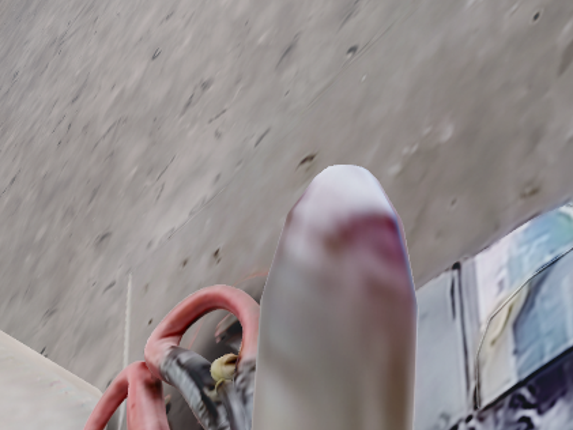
(1) From where this photo was taken, how far away is point (549, 272)?
(a) 34.3 centimeters
(b) 20.4 centimeters
Solution: a
(2) Point (508, 381) or point (402, 410), which one's closer?
(a) point (508, 381)
(b) point (402, 410)
Solution: b
(3) Does point (296, 298) appear deeper in the image than point (542, 232)?
(a) Yes
(b) No
Solution: b
(4) point (557, 233) further than 68 centimeters from cam
(a) No
(b) Yes
Solution: a
(5) Work out how far point (504, 336) is from the camera's viewpoint.
(a) 34.4 centimeters
(b) 20.6 centimeters
Solution: a
(6) How far would I have to move to get from point (549, 272) to point (542, 232) in a straight line? (in cm)
Solution: 1.7 centimeters
